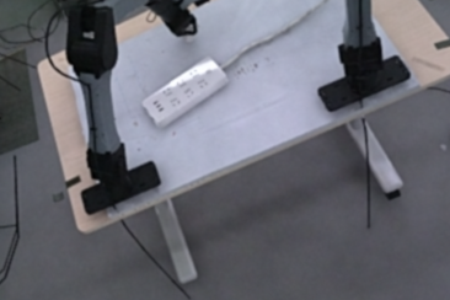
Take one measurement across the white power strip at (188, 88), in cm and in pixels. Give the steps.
Real size: about 23.2 cm
Endpoints: (151, 115), (224, 64)
Apparent size = sqrt((224 - 151)^2 + (115 - 64)^2) = 89 px
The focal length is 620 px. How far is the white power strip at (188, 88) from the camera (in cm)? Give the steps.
Depth = focal length * real size / apparent size = 620 * 23.2 / 89 = 161.6 cm
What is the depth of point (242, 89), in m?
1.564
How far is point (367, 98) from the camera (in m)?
1.443
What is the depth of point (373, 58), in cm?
134.0
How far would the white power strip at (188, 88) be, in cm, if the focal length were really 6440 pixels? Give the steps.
Depth = focal length * real size / apparent size = 6440 * 23.2 / 89 = 1678.7 cm
